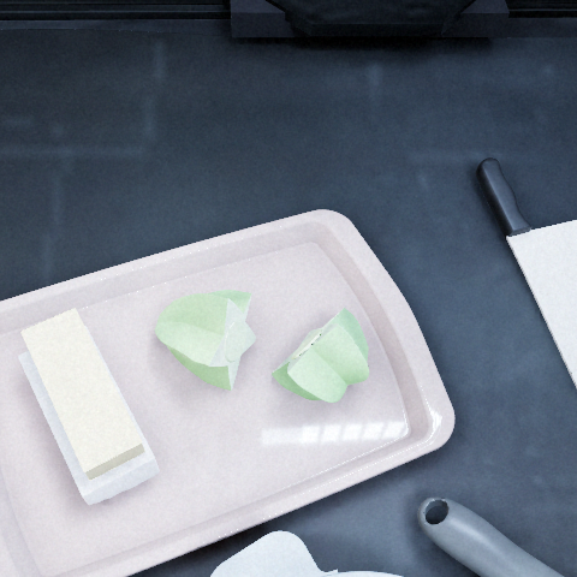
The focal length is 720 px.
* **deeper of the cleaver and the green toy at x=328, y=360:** the cleaver
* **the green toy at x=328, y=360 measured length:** 0.045 metres
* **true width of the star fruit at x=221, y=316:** 0.044 metres
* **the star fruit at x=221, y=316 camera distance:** 0.331 metres
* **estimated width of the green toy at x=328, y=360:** 0.032 metres
